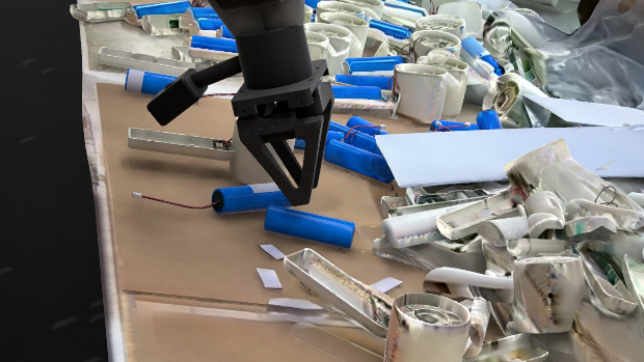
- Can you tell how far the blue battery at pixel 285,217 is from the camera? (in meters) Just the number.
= 1.46
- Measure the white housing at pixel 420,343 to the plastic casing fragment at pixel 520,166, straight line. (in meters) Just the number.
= 0.29
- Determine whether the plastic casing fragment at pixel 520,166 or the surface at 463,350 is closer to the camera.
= surface at 463,350
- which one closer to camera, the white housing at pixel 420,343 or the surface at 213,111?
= white housing at pixel 420,343
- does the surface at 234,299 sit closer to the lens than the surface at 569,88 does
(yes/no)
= Yes.
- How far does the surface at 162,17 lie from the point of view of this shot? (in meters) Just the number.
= 2.00
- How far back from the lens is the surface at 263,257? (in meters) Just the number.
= 1.42
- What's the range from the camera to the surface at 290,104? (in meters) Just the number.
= 1.39
